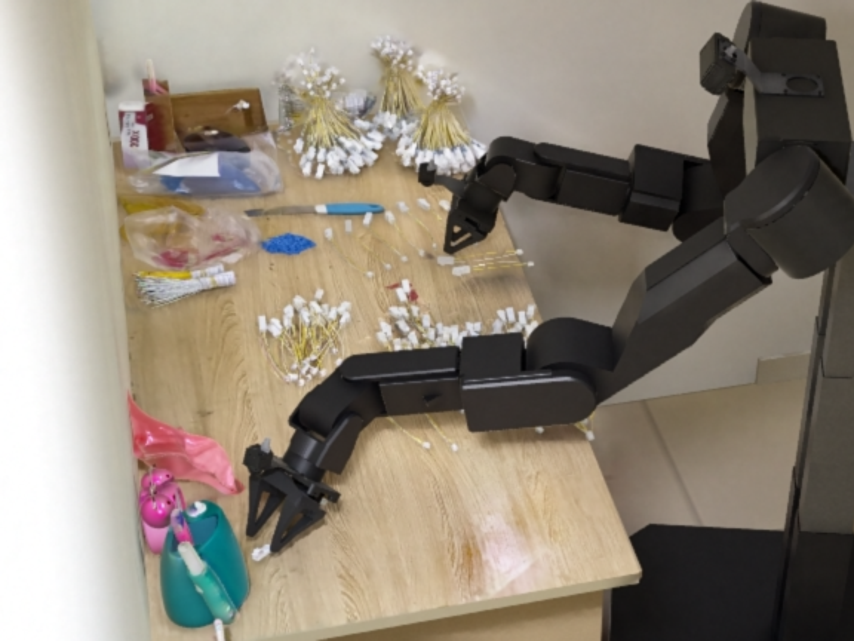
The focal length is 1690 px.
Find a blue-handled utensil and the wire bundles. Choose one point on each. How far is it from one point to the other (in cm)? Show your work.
Blue-handled utensil: at (279, 209), depth ≈ 276.7 cm
Wire bundles: at (326, 137), depth ≈ 288.2 cm
Difference in the image plane ≈ 14.5 cm
Depth difference = 288.2 − 276.7 = 11.5 cm
Straight-line distance = √(difference in the image plane² + depth difference²) = √(14.5² + 11.5²) = 18.5 cm
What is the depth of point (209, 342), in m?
2.485
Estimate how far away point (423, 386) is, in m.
2.108
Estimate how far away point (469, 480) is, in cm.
225.7
